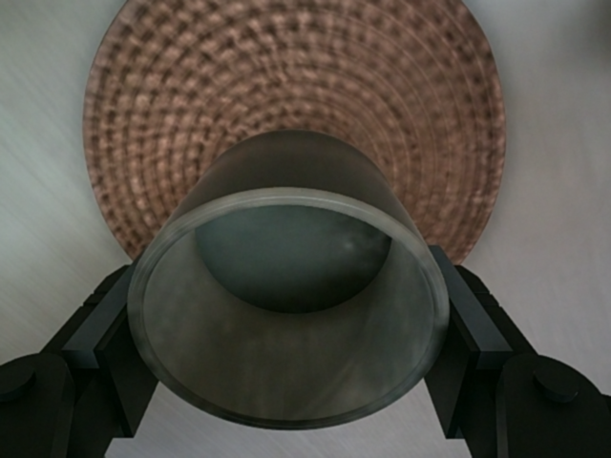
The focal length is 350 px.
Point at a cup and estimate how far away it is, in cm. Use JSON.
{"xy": [304, 332], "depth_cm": 10.1}
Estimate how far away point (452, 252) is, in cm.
15.1
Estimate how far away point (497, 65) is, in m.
0.124
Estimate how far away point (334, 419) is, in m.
0.077
